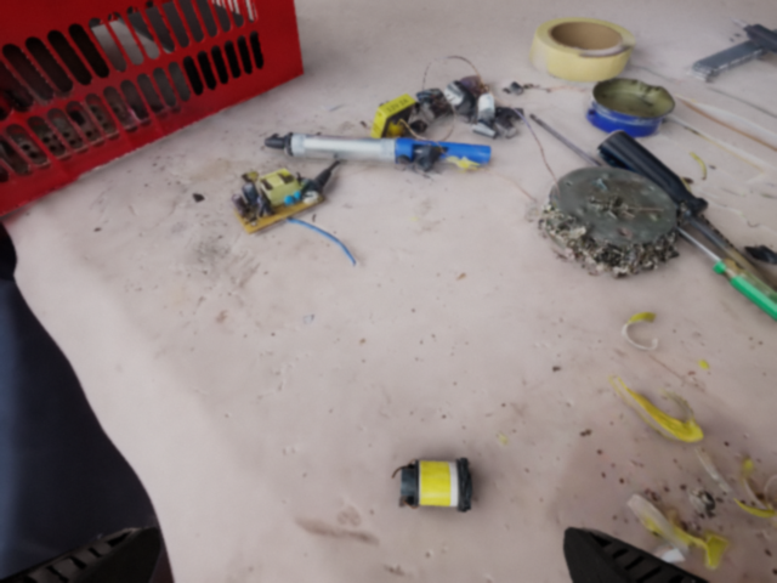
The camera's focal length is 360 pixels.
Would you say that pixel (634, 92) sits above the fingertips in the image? yes
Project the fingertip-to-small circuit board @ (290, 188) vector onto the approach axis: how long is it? 17.6 centimetres
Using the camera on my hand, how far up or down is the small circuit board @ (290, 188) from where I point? 10.7 centimetres up
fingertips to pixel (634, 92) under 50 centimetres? yes
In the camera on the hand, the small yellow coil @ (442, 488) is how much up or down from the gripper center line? 2.9 centimetres down
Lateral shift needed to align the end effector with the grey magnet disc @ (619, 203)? 15.0 centimetres to the right
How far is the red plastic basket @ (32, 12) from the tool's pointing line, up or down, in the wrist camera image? 20.7 centimetres up
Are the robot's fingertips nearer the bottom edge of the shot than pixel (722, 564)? no
